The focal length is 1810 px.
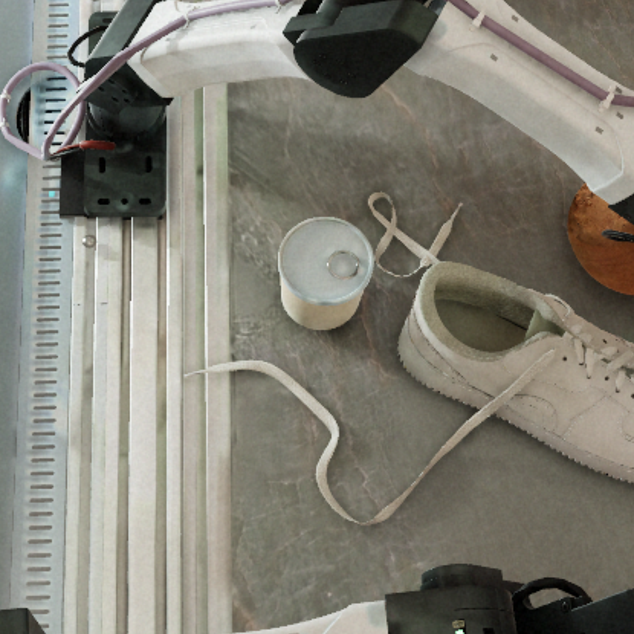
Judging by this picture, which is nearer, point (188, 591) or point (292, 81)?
point (188, 591)

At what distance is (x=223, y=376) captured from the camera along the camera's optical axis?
1489 mm

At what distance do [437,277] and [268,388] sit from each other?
0.581 feet

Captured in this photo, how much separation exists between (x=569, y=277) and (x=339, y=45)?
38.5 cm

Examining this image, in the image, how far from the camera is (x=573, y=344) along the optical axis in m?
1.37

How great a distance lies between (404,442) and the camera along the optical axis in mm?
1445

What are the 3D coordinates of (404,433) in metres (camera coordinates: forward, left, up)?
(1.448, -0.069, -0.092)

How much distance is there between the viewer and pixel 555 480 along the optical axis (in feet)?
4.70

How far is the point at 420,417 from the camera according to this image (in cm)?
145.4

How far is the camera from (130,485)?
4.688 ft

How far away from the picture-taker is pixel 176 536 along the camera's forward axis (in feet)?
4.63

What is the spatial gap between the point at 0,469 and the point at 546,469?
0.43 meters

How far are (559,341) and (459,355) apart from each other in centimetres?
7.7

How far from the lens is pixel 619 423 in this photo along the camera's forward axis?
4.584 feet

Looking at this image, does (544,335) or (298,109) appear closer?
(544,335)

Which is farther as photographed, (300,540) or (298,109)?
(298,109)

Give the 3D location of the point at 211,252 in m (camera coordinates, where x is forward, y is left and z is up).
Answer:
(1.537, 0.089, 0.054)
